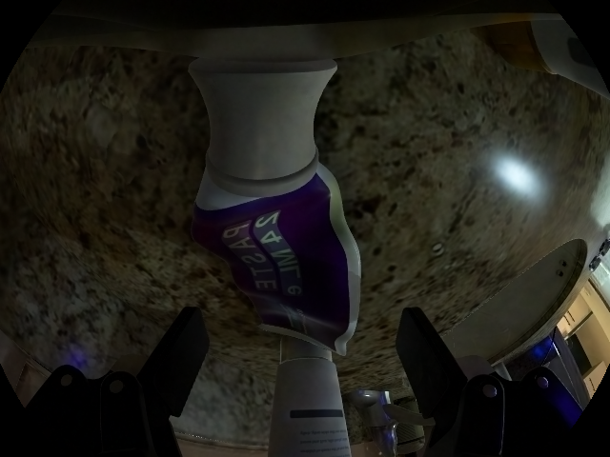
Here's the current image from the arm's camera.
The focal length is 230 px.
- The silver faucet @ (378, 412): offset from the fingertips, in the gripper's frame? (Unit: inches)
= right by 4.4, down by 11.1, forward by 3.5
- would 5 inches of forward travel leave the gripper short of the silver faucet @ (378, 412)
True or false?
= False
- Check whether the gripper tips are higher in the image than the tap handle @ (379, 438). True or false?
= True
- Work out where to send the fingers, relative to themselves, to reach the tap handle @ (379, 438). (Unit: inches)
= right by 4.4, down by 12.0, forward by 1.9
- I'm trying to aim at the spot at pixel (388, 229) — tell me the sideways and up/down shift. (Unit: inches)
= right by 1.5, up by 1.2
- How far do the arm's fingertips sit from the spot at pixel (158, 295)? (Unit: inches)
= 3.8
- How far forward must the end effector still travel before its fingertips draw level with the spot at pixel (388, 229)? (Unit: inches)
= 0.6
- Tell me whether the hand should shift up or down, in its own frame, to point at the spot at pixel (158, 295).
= down
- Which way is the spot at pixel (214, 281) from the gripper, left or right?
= left
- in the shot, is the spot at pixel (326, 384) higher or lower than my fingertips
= Lower
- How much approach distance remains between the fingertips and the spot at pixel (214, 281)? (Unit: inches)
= 0.9
